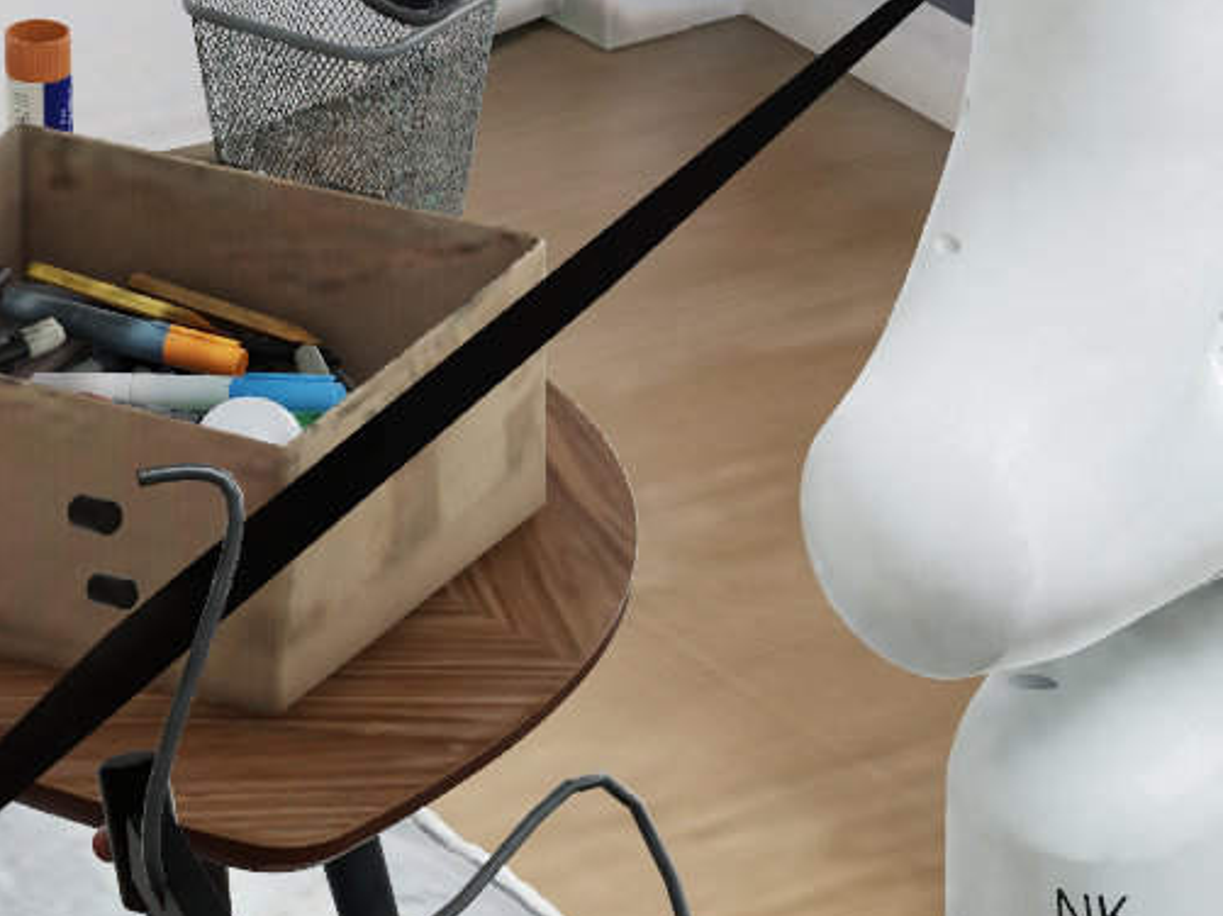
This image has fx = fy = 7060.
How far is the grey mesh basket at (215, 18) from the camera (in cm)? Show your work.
Actual size ≈ 11.5 cm
Edge pixels: (194, 36), (482, 91)
Size in the image = √((482 - 194)² + (91 - 36)²) = 293 px
Depth = focal length × actual size / size in the image = 7060 × 11.5 / 293 = 277.1 cm
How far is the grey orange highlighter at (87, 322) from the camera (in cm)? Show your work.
Actual size ≈ 10.2 cm
Edge pixels: (0, 299), (248, 365)
Size in the image = √((248 - 0)² + (365 - 299)²) = 257 px
Depth = focal length × actual size / size in the image = 7060 × 10.2 / 257 = 280.2 cm
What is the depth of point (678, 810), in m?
4.44
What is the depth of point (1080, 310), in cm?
217.5
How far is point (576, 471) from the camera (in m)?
2.68
